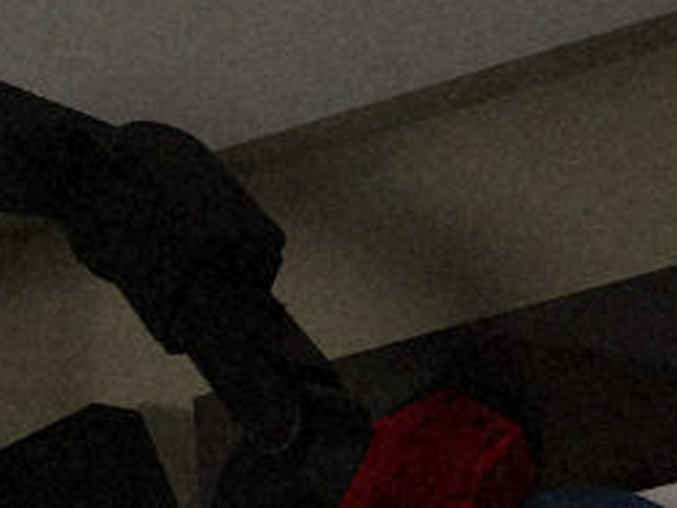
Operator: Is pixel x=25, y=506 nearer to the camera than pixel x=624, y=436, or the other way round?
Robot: Pixel x=624, y=436.
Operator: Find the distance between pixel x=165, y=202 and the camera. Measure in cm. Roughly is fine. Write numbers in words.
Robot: Eighty-six centimetres.
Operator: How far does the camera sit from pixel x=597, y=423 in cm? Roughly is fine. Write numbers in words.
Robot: One hundred twenty-six centimetres.
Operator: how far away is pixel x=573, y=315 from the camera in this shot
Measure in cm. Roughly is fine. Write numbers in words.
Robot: One hundred fifty-six centimetres.
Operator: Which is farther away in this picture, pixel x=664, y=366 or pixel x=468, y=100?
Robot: Pixel x=468, y=100.
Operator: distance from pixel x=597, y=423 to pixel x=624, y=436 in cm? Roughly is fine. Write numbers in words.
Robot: Four centimetres.
